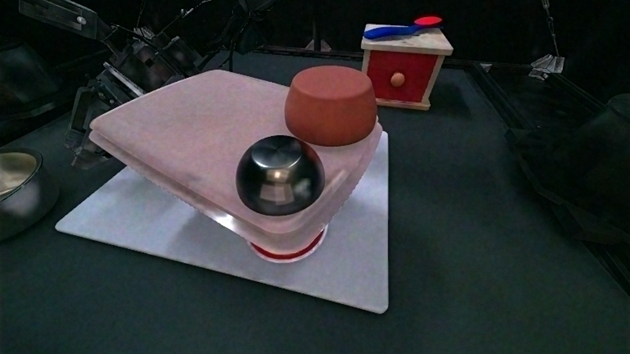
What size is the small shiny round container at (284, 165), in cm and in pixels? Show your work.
Physical size ≈ 4.6 cm
Edges: (235, 175), (324, 175)
Apparent size = 324 - 235 = 89 px
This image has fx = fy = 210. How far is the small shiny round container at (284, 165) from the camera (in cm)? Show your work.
Depth = focal length · physical size / apparent size = 210 · 4.6 / 89 = 10.9 cm
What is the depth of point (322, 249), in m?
0.216
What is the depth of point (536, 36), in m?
0.512
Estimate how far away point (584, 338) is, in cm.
17.3
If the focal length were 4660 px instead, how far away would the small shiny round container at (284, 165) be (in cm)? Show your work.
Depth = focal length · physical size / apparent size = 4660 · 4.6 / 89 = 240.9 cm
